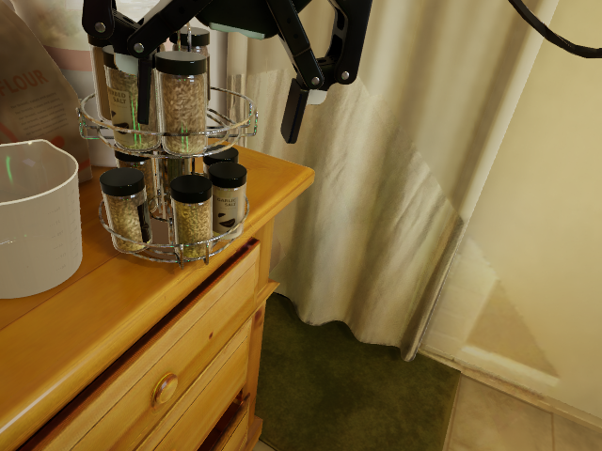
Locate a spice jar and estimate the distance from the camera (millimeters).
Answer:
(174,104), 374 millimeters

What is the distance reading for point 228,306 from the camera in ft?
2.237

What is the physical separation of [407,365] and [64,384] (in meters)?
1.325

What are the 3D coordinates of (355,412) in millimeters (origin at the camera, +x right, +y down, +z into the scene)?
(170, 589, 1313)

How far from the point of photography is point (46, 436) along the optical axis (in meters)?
0.422

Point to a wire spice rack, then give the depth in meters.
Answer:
(164, 234), 0.527 meters

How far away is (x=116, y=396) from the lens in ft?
1.598

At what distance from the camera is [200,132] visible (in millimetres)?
388

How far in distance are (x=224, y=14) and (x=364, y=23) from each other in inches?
3.13

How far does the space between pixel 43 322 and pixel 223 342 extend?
357 millimetres

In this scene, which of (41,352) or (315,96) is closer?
(315,96)

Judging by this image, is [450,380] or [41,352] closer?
[41,352]

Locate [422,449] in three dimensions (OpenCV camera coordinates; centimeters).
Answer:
(36.1, 66.5, 123.9)

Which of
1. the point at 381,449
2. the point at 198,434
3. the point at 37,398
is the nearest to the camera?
the point at 37,398

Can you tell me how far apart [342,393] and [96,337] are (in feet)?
3.670

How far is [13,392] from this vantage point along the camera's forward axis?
33.9 centimetres

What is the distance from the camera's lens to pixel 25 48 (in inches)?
20.18

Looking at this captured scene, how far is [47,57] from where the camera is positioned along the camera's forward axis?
1.757ft

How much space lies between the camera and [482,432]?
4.358ft
